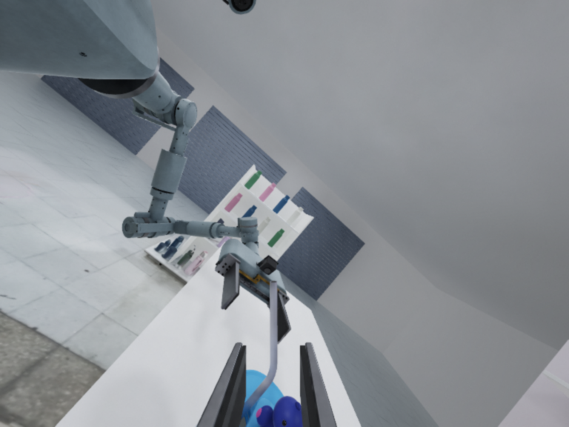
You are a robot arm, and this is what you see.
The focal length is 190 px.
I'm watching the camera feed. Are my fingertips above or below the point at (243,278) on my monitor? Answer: below
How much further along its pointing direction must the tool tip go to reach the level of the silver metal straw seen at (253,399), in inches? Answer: 1.5 inches
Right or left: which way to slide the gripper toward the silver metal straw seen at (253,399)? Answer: left
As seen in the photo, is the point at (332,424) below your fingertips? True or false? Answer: true
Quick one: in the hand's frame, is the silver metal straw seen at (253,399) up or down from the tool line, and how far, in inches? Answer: 2.1 inches down
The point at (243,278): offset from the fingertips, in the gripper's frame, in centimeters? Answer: 7.1 centimeters left, 2.6 centimeters down and 24.8 centimeters forward
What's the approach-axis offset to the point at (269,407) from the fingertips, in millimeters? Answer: 28 millimeters
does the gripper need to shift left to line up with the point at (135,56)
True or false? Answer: true
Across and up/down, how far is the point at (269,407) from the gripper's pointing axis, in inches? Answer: 0.2 inches left and 1.9 inches down
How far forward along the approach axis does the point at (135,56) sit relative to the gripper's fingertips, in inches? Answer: 6.7 inches
